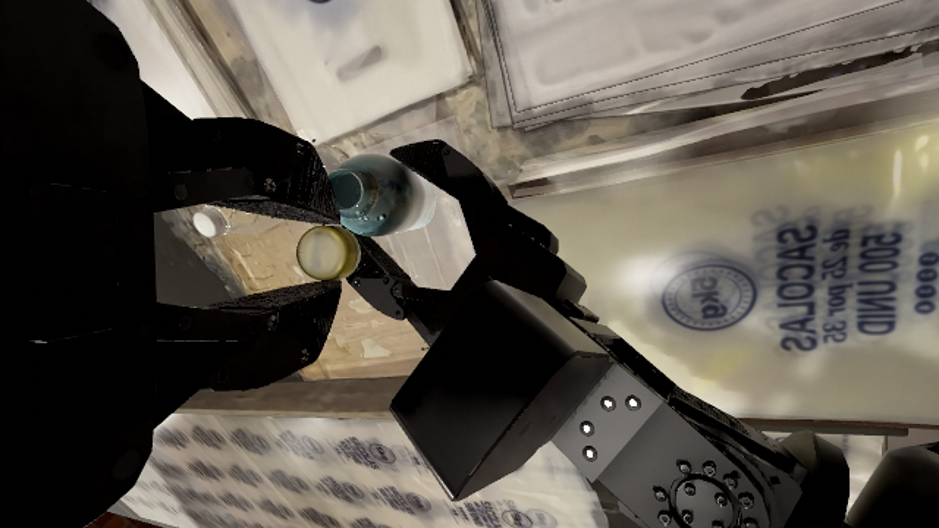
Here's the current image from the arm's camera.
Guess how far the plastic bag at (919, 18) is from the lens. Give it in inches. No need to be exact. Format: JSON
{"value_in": 11}
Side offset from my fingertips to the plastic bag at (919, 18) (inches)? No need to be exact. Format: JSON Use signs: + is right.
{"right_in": 15}
